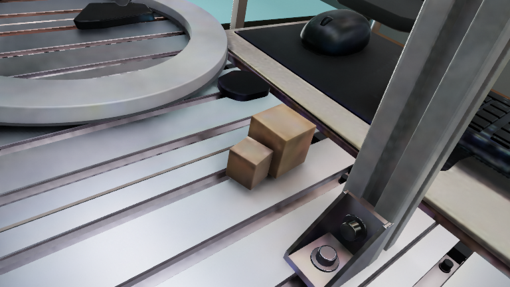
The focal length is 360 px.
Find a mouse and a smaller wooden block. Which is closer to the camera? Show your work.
Mouse: at (348, 38), depth ≈ 38.8 cm
Smaller wooden block: at (255, 157), depth ≈ 21.3 cm
Comparison: 21.3 < 38.8
Closer to the camera: smaller wooden block
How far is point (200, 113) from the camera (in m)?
0.276
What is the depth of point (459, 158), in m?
0.282
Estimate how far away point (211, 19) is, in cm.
39.2
